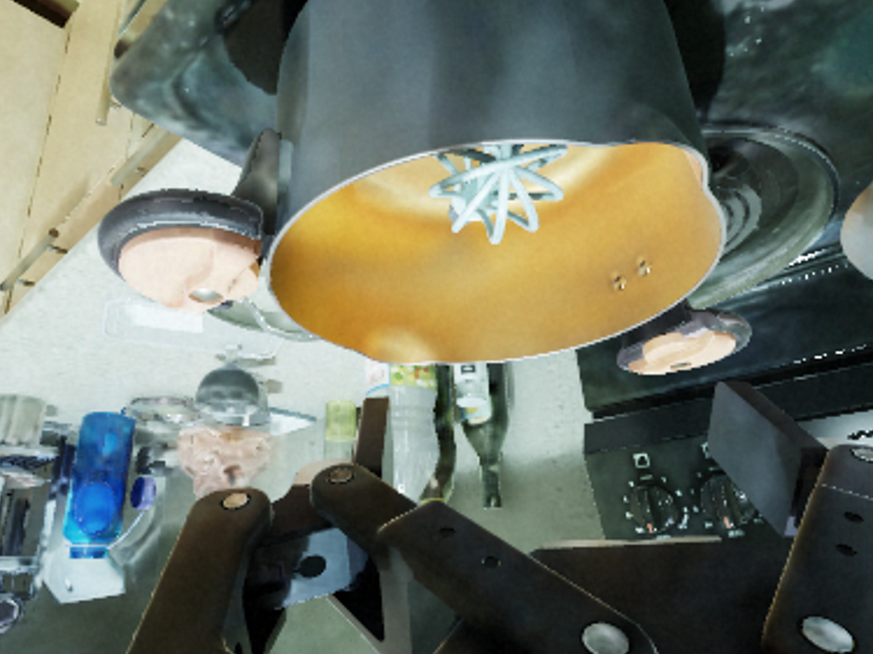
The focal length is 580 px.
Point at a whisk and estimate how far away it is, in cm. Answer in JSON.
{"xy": [471, 205], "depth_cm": 20.9}
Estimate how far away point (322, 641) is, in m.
1.093
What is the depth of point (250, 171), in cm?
23.7
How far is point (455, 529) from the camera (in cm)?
8.6
